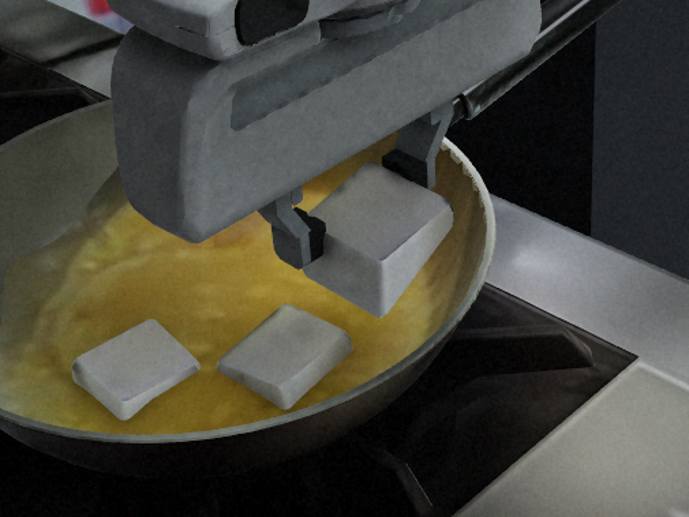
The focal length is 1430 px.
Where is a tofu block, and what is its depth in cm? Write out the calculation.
Position in the image: (375, 233)
Opposite edges: (328, 289), (409, 180)
Apparent size = √((409 − 328)² + (289 − 180)²) = 136 px
Physical size ≈ 5.8 cm
Depth = focal length × physical size / apparent size = 1430 × 5.8 / 136 = 61.0 cm
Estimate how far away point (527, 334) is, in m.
0.706
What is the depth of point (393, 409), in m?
0.774
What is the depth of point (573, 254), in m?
0.789
